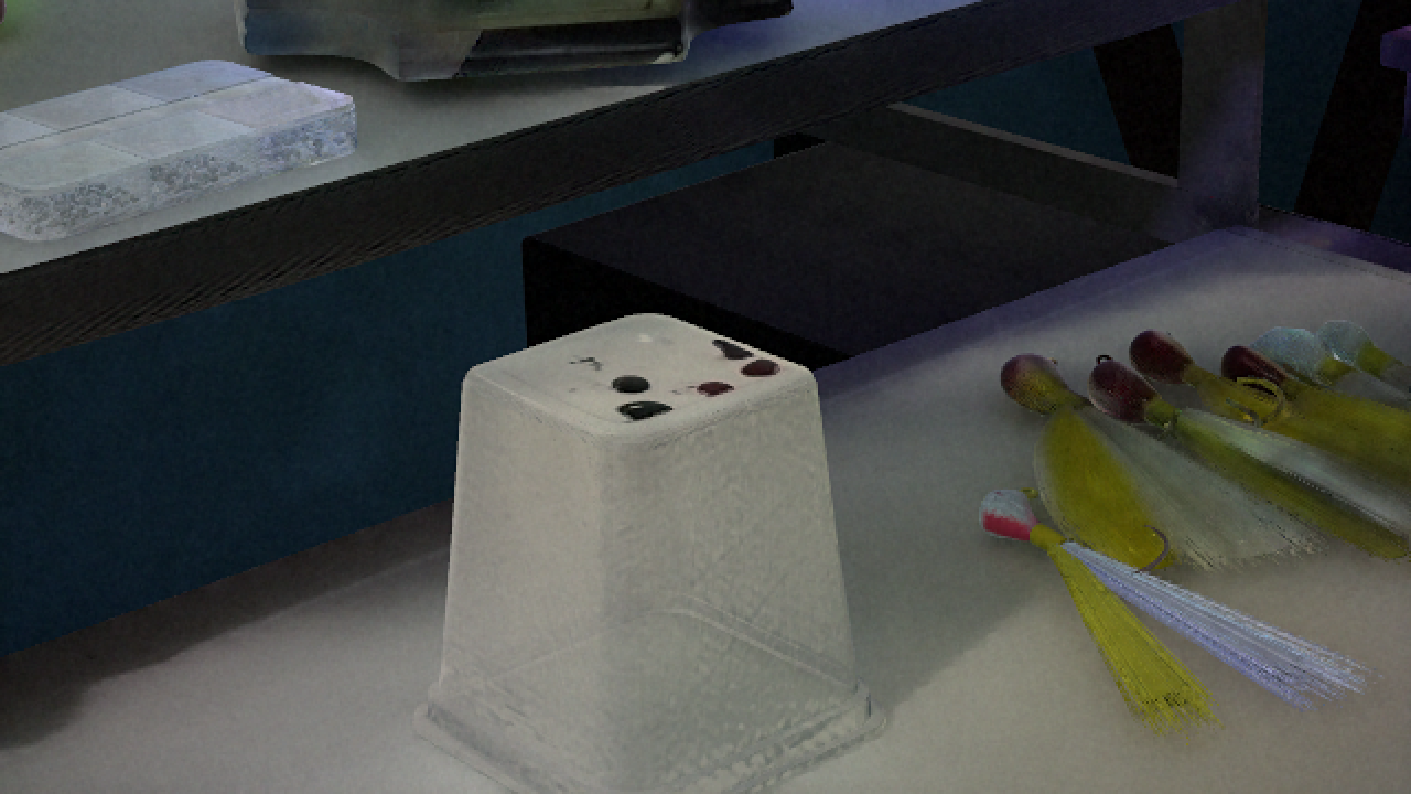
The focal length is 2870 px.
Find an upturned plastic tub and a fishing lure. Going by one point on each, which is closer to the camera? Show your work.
Upturned plastic tub: at (669, 603), depth ≈ 52.8 cm
Fishing lure: at (1306, 479), depth ≈ 66.1 cm
Compare the depths: 52.8 < 66.1
Closer to the camera: upturned plastic tub
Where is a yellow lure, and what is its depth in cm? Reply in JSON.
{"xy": [1103, 490], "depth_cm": 65.5}
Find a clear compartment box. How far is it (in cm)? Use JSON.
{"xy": [133, 164], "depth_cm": 56.2}
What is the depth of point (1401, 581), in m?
0.628
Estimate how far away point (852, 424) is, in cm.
71.7
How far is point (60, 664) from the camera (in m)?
0.606
